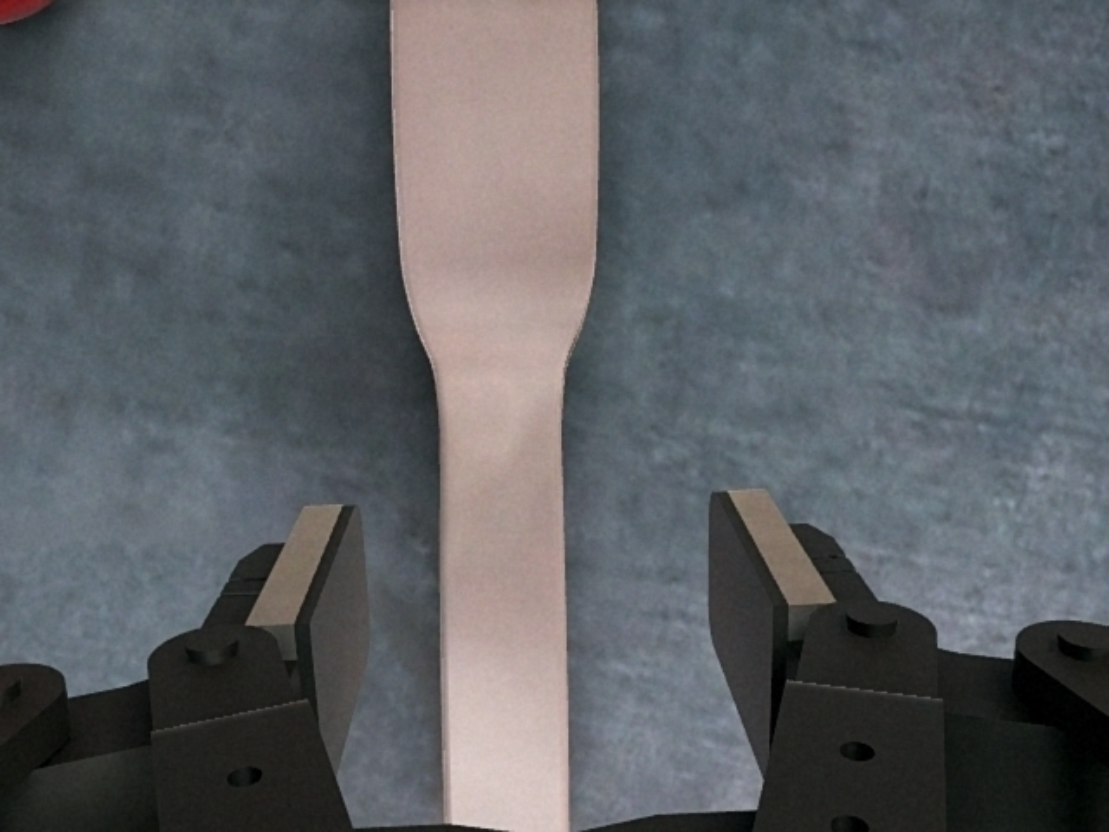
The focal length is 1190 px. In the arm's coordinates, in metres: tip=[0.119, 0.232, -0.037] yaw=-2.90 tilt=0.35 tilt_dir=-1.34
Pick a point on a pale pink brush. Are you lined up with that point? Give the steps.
Pale pink brush: at (505, 689)
Going straight down, the gripper lands at: (534, 554)
Gap right in the picture ~ -0.006 m
Gap up in the picture ~ -0.023 m
Picture right, in the arm's axes = (cos(yaw), sin(yaw)) = (cos(-2.90), sin(-2.90)) = (-0.971, -0.239)
Picture up, in the arm's axes = (-sin(yaw), cos(yaw)) = (0.239, -0.971)
Move = gap right * picture right + gap up * picture up = -0.006 * (-0.971, -0.239) + (-0.023) * (0.239, -0.971) = (0.000, 0.024) m
Goal = tip + move = (0.119, 0.232) + (0.000, 0.024) = (0.119, 0.256) m
Length of the move = sqrt(0.000**2 + 0.024**2) = 0.024 m
Lined up (within 0.02 m)? 0.024 >= 0.02, so no
